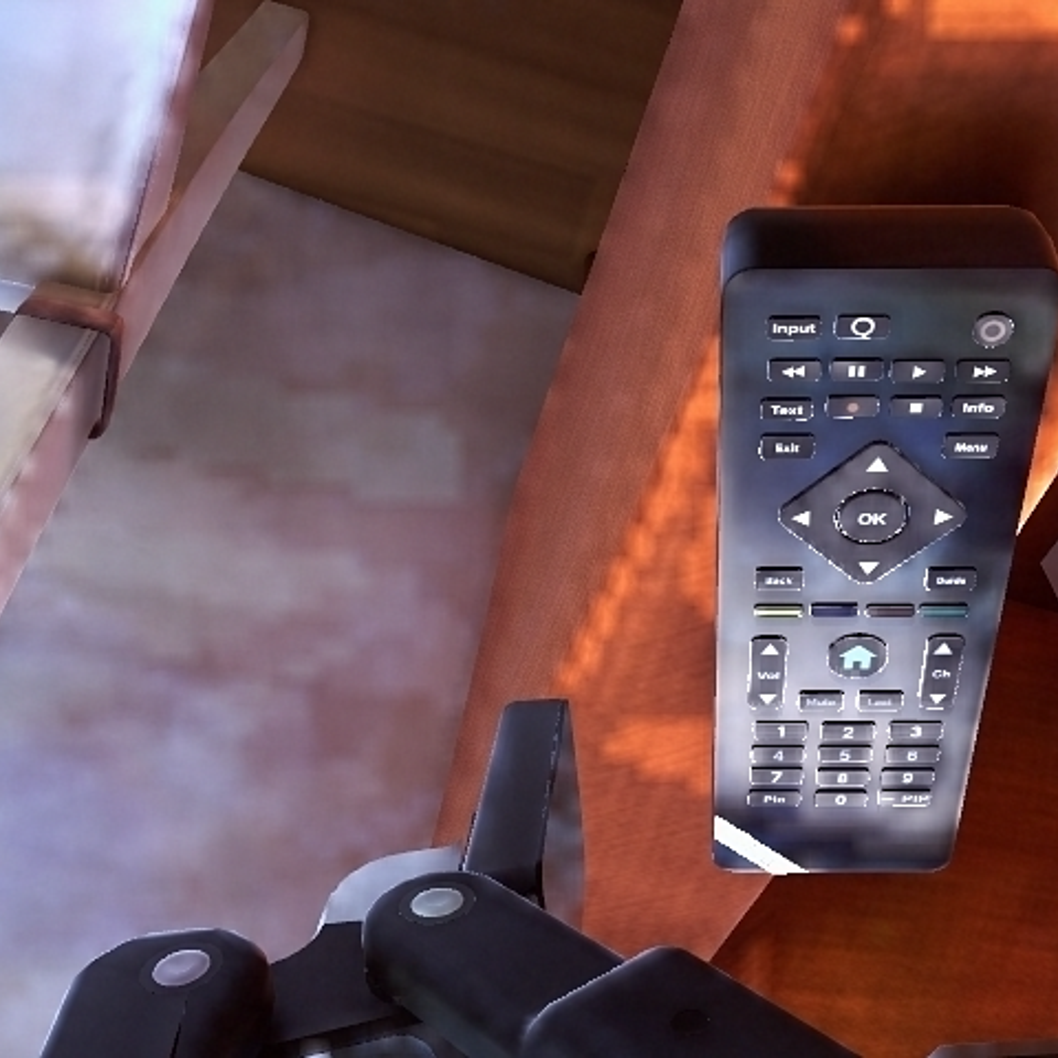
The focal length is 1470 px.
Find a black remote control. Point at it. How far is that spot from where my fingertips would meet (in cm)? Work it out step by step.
Where the fingertips would meet: at (940, 703), depth ≈ 17.2 cm
Black remote control: at (937, 362), depth ≈ 24.0 cm
Ahead = object depth - fingertip depth = 24.0 - 17.2 = 6.8 cm
Right of the fingertips ≈ 1.3 cm
Down from the fingertips ≈ -4.8 cm
Distance = sqrt(ahead^2 + right^2 + down^2) = sqrt(6.8^2 + 1.3^2 + (-4.8)^2) = 8.4 cm
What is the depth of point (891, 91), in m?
0.240
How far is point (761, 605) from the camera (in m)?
0.279
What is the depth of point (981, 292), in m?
0.232
